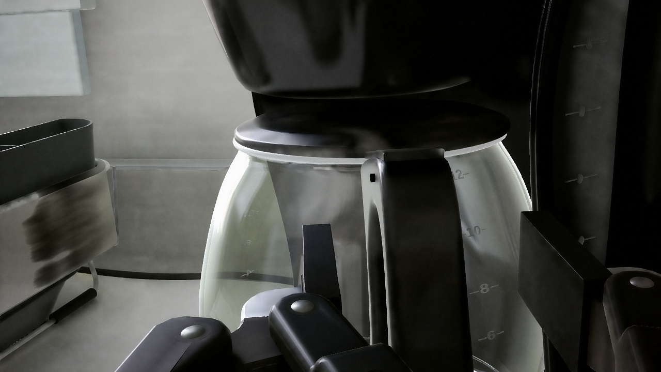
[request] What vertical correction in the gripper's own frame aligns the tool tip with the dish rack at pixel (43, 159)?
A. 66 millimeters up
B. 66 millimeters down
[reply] B.
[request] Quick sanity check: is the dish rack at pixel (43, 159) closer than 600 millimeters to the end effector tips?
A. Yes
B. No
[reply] A.
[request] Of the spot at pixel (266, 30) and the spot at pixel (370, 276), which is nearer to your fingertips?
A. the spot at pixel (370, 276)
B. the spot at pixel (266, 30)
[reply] A.
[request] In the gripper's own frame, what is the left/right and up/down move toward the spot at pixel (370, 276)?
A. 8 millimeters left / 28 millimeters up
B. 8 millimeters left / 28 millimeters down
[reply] B.
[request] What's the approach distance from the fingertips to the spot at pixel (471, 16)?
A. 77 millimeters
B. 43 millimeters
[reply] A.
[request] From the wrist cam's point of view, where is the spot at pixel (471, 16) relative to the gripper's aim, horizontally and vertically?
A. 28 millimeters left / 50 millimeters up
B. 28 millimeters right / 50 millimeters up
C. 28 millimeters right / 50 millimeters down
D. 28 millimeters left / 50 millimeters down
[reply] B.
